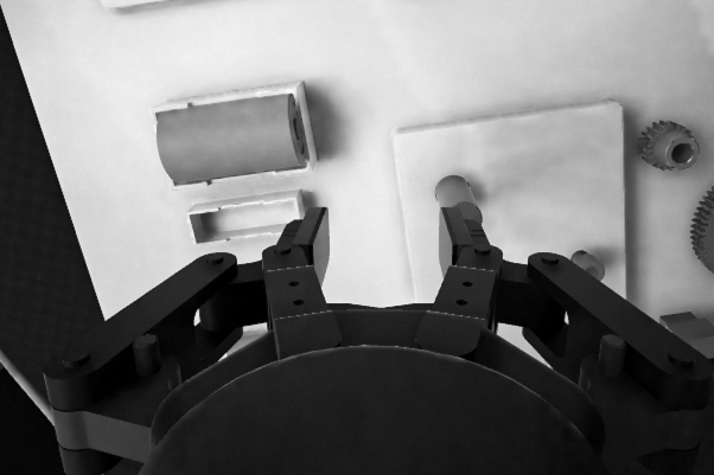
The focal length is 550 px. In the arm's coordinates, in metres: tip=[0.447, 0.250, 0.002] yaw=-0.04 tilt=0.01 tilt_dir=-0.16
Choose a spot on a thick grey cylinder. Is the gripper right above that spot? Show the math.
Thick grey cylinder: pixel (216, 132)
Where the gripper would land: (384, 178)
Offset right in the image ~ -0.070 m
Offset up in the image ~ 0.030 m
Image right, in the arm's axes = (cos(yaw), sin(yaw)) = (cos(-0.04), sin(-0.04)) = (0.999, -0.040)
Image up, in the arm's axes = (-sin(yaw), cos(yaw)) = (0.040, 0.999)
Move = offset right * image right + offset up * image up = -0.070 * (0.999, -0.040) + 0.030 * (0.040, 0.999) = (-0.069, 0.033) m
Target = tip + move = (0.447, 0.250) + (-0.069, 0.033) = (0.378, 0.283) m
Length of the move = sqrt((-0.069)**2 + 0.033**2) = 0.076 m
Lined up (within 0.02 m)? 0.076 >= 0.02, so no
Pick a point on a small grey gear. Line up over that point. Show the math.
Small grey gear: pixel (661, 141)
Where the gripper would land: (384, 178)
Offset right in the image ~ 0.128 m
Offset up in the image ~ 0.021 m
Image right, in the arm's axes = (cos(yaw), sin(yaw)) = (cos(-0.04), sin(-0.04)) = (0.999, -0.040)
Image up, in the arm's axes = (-sin(yaw), cos(yaw)) = (0.040, 0.999)
Move = offset right * image right + offset up * image up = 0.128 * (0.999, -0.040) + 0.021 * (0.040, 0.999) = (0.129, 0.016) m
Target = tip + move = (0.447, 0.250) + (0.129, 0.016) = (0.576, 0.266) m
Length of the move = sqrt(0.129**2 + 0.016**2) = 0.130 m
Lined up before moving (within 0.02 m)? 0.130 >= 0.02, so no
